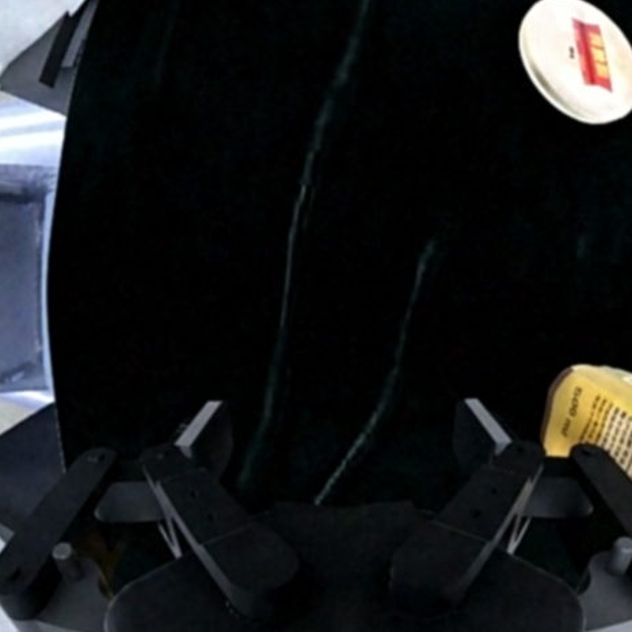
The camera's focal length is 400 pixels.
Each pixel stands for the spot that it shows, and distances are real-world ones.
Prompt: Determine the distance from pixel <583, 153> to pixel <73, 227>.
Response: 11.3 inches.

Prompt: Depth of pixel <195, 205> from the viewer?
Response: 7.3 inches.

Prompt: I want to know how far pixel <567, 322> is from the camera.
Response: 7.3 inches.

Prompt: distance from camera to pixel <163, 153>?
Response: 7.2 inches.

